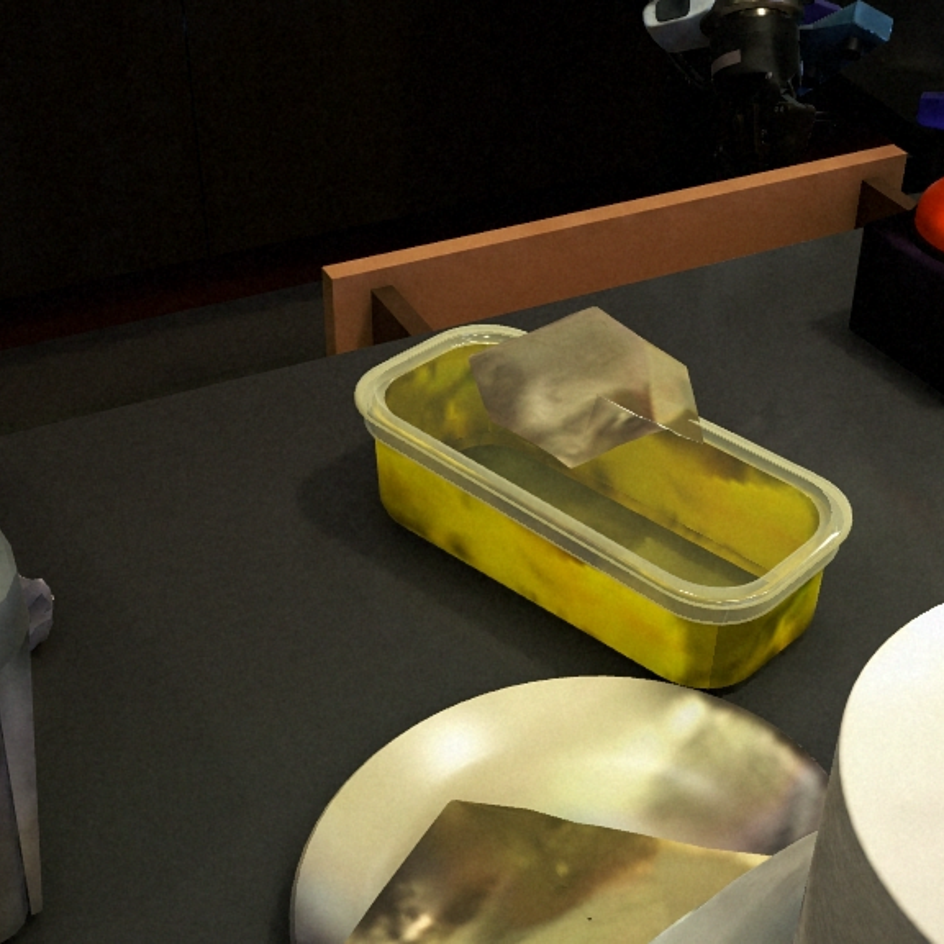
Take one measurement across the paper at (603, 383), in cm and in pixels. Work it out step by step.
Actual size ~ 10.4 cm
Opposite edges: (485, 407), (686, 367)
Size in pixels = sqrt((686 - 485)**2 + (407 - 367)**2) = 205 px
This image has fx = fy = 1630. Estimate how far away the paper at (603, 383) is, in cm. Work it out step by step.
Distance from the camera = focal length * actual size / size in pixels = 1630 * 10.4 / 205 = 82.7 cm
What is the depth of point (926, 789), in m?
0.395
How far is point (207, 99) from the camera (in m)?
2.466
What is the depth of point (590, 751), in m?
0.686
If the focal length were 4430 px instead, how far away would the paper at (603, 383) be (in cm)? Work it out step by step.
Distance from the camera = focal length * actual size / size in pixels = 4430 * 10.4 / 205 = 224.7 cm
